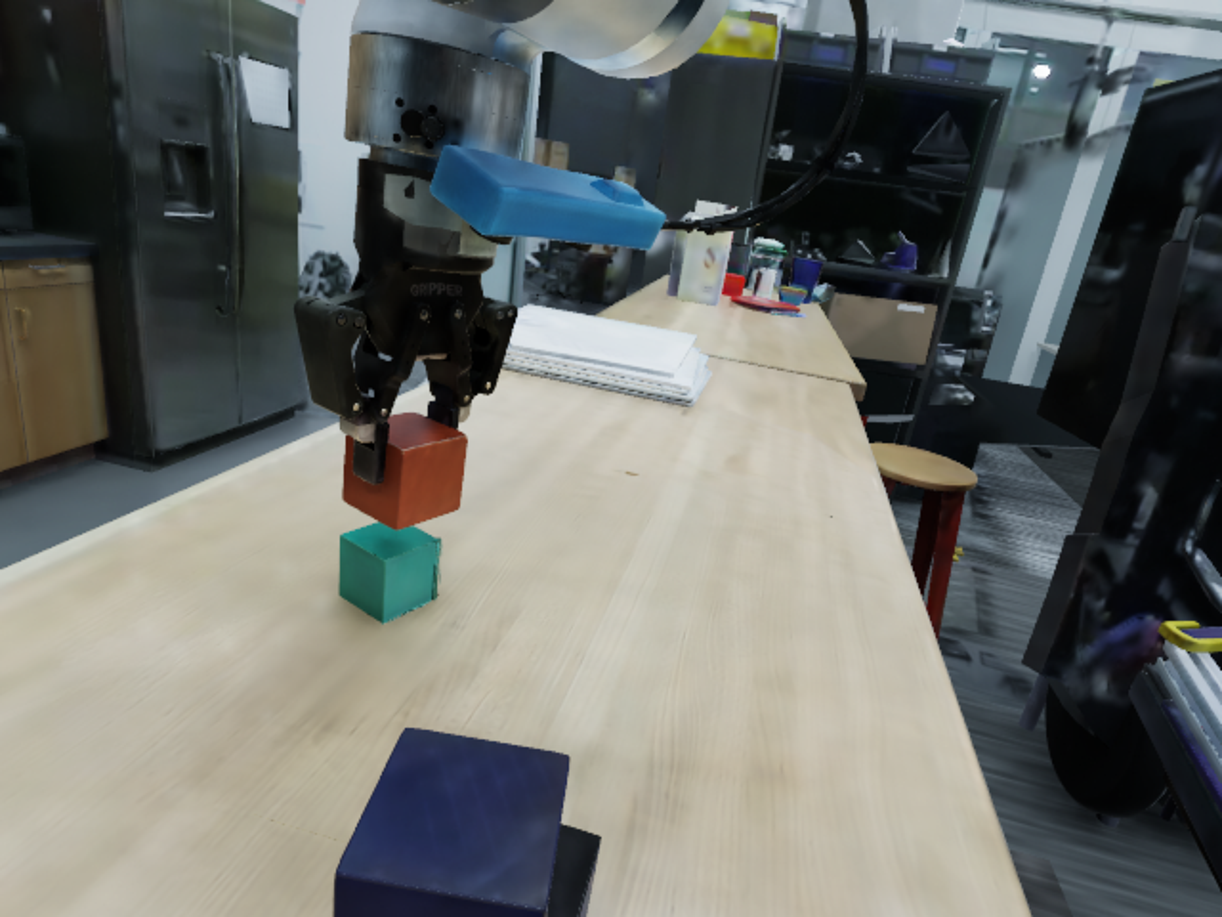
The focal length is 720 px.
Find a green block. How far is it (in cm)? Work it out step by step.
Location: (379, 558)
Edges: (340, 570), (440, 576)
Apparent size = √((440 − 340)² + (576 − 570)²) = 100 px
Real size ≈ 6.3 cm
Depth = focal length × real size ÷ apparent size = 720 × 6.3 ÷ 100 = 45.4 cm
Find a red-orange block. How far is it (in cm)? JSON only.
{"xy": [438, 480], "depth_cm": 42.5}
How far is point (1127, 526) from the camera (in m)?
1.549
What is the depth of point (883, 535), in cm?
70.3
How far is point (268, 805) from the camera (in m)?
0.315
